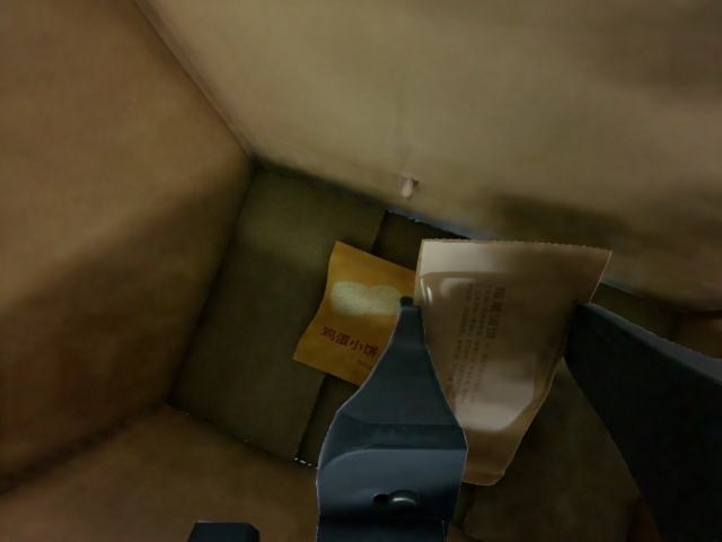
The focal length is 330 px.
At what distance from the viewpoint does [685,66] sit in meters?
0.06

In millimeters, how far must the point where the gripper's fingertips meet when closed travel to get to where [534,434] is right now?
107

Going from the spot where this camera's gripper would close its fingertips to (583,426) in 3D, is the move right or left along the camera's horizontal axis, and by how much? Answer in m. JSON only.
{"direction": "right", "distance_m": 0.076}

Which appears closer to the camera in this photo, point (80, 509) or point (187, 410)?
point (80, 509)

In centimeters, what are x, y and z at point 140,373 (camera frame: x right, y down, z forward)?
(-10.8, 5.0, 16.1)

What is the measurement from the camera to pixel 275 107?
0.13m

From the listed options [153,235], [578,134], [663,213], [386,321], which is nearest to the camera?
[578,134]

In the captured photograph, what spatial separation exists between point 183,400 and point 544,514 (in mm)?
212

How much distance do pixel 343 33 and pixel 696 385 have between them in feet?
0.37

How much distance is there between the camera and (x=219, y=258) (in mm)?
197

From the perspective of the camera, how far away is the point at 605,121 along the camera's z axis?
3.18 inches

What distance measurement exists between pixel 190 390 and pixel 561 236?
21.6 centimetres

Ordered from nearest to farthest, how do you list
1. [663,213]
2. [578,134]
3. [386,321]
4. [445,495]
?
1. [445,495]
2. [578,134]
3. [663,213]
4. [386,321]

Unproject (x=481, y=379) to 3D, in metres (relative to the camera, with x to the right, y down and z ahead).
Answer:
(0.044, 0.040, 0.120)

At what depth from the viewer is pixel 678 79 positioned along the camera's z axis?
6.5cm

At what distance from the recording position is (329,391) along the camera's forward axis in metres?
0.19

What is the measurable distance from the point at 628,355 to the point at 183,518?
0.539ft

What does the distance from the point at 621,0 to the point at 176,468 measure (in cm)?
20.9

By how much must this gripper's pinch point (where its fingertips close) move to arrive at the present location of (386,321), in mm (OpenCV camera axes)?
(-34, 9, 52)

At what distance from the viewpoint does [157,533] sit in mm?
118

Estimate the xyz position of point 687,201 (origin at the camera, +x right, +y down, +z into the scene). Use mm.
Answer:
(100, -21, 101)

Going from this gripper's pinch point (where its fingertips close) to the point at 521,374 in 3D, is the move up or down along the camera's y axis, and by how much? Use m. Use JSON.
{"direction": "down", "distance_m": 0.020}

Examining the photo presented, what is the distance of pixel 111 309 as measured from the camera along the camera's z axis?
130mm

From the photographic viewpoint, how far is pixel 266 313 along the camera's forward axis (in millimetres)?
194

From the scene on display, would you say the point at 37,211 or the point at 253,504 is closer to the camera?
the point at 37,211

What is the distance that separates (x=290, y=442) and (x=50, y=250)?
0.14m

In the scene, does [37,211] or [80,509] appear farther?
[80,509]
